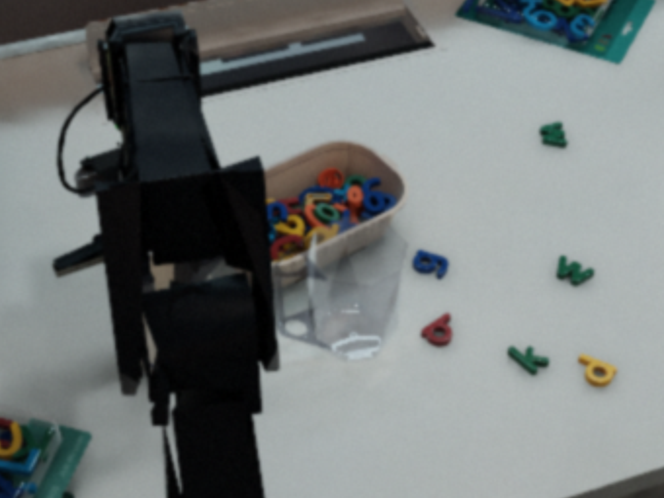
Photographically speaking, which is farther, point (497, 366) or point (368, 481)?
point (497, 366)

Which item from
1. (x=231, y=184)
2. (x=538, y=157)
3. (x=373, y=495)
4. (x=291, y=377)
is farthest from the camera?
(x=538, y=157)

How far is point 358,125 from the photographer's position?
131.3 centimetres

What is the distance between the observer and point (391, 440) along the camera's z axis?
104.0cm

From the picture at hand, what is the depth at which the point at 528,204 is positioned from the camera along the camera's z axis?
124.0cm

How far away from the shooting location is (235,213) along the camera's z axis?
660 mm

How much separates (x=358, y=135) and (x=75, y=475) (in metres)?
0.471

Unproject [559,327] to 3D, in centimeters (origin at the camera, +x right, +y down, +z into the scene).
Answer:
(19.4, 6.7, 113.1)

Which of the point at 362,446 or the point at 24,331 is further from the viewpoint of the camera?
the point at 24,331

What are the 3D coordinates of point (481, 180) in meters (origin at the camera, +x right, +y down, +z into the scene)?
(0.142, -0.065, 1.261)

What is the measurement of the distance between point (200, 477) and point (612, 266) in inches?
24.04

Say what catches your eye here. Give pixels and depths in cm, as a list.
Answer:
- clear container [346, 278]: 111.9 cm

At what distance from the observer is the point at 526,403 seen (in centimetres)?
107.1

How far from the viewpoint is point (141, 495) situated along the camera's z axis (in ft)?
3.262

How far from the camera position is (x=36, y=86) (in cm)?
134.3

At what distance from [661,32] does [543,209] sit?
0.328 meters

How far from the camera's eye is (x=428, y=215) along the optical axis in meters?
1.224

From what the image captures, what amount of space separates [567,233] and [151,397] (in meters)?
0.638
